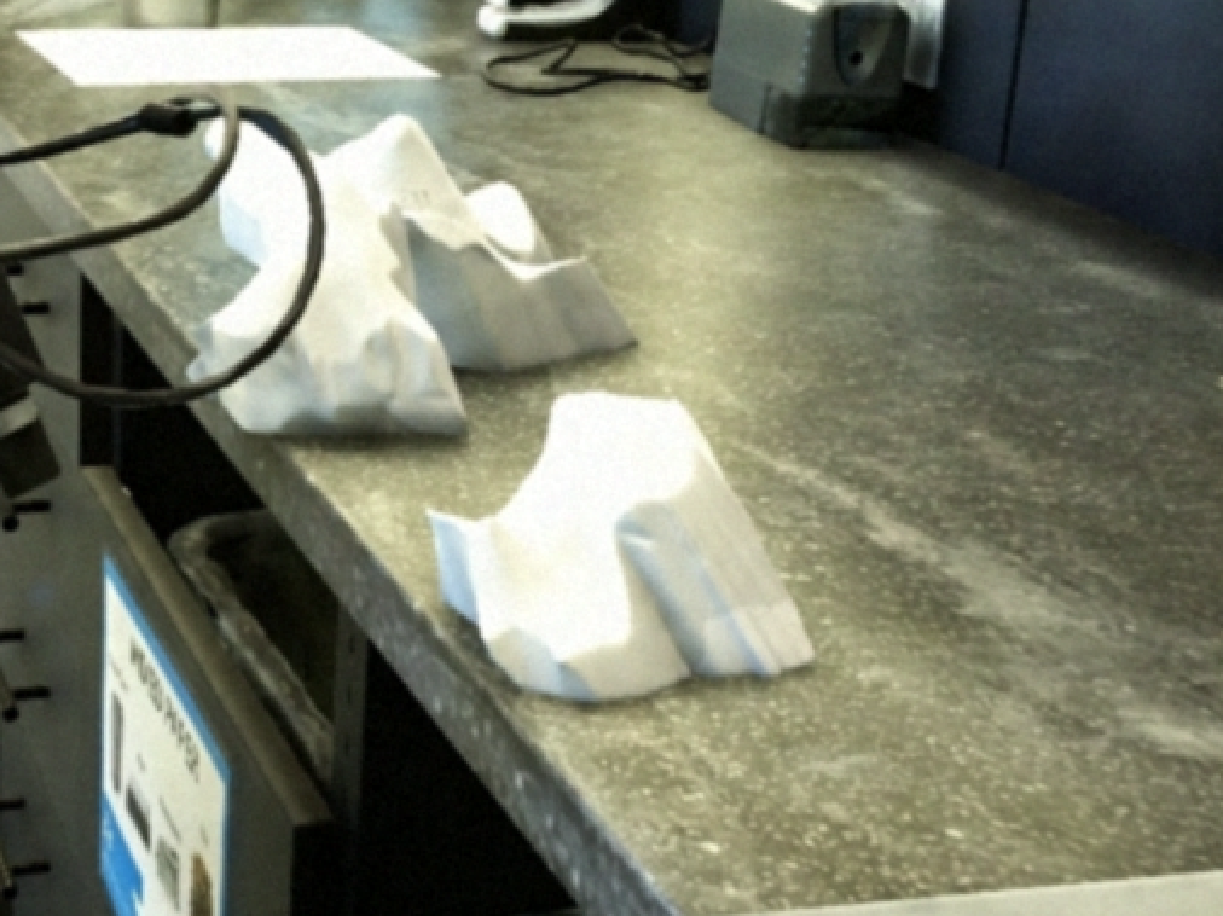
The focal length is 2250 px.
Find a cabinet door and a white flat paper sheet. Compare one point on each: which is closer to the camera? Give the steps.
Cabinet door: pixel (218, 835), depth ≈ 112.2 cm
White flat paper sheet: pixel (303, 49), depth ≈ 181.1 cm
Comparison: 112.2 < 181.1
Closer: cabinet door
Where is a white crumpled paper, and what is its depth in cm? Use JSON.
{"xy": [554, 593], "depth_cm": 73.2}
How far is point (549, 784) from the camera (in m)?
0.686
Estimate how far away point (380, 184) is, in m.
1.044
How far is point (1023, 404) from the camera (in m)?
1.033
